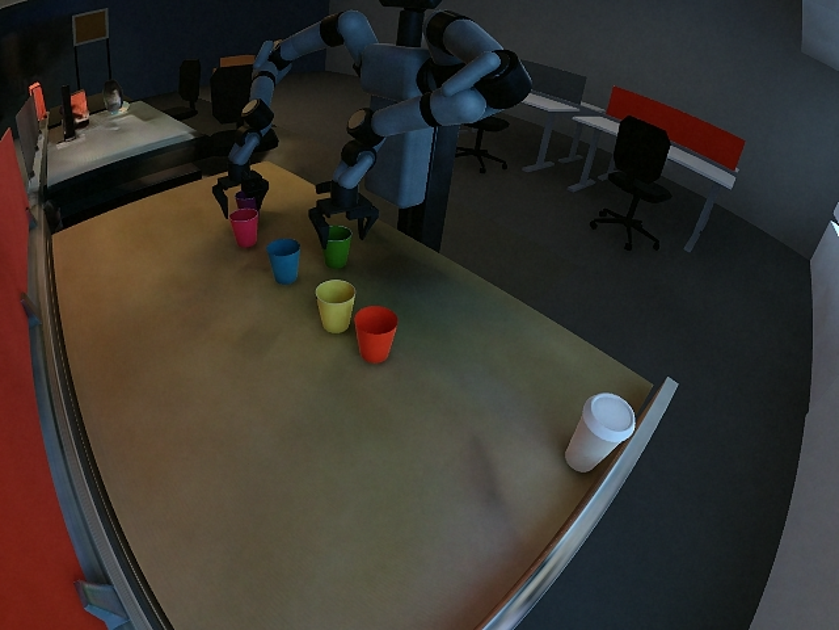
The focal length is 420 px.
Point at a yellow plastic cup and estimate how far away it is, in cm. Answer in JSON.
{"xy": [332, 306], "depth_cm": 76.7}
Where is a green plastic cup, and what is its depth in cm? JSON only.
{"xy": [334, 250], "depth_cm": 95.7}
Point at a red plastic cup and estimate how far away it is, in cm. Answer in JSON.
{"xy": [375, 347], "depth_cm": 73.8}
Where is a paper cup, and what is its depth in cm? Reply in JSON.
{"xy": [607, 421], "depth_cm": 55.9}
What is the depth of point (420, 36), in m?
0.826
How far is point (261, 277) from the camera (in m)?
0.943
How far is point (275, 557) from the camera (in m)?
0.472
